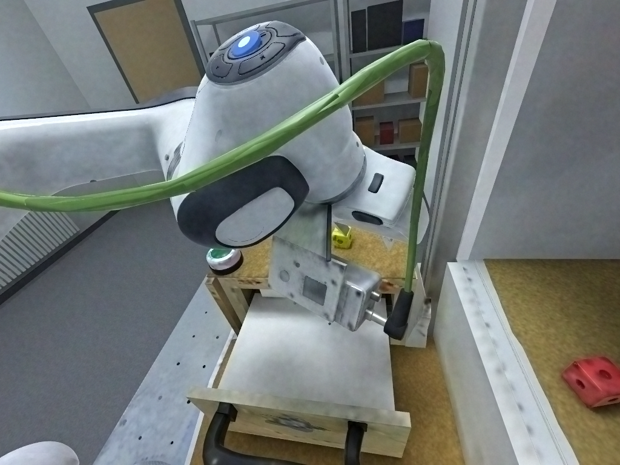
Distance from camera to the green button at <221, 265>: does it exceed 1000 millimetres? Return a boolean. false
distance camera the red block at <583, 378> 267 millimetres
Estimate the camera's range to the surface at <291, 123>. 74 millimetres
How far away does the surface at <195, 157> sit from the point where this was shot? 183 millimetres
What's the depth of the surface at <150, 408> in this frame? 750 millimetres
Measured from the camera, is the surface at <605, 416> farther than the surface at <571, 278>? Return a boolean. false
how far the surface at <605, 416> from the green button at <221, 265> 547 millimetres
